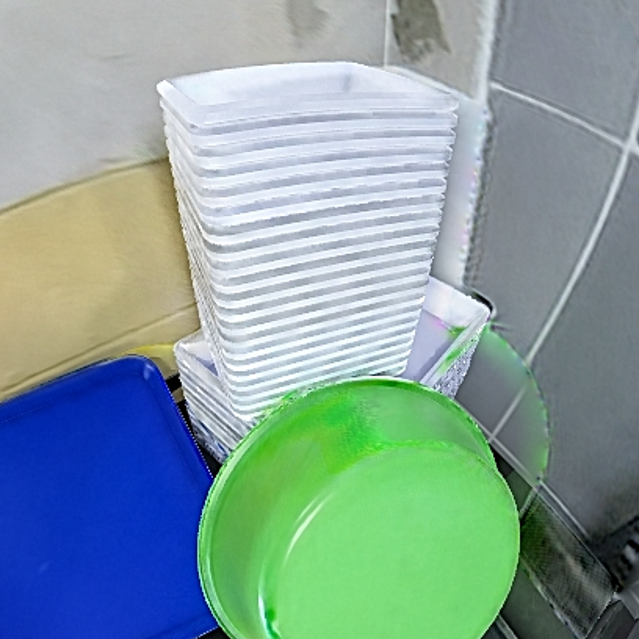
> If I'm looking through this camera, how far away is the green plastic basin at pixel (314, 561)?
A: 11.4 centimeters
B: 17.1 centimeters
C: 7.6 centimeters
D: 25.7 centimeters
D
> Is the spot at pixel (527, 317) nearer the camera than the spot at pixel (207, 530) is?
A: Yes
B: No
B
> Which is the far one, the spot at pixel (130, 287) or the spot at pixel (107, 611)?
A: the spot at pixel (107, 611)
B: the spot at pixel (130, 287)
B
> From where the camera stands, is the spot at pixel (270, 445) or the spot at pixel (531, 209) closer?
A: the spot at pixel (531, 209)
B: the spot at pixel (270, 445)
B
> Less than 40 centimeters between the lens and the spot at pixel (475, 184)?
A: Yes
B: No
B
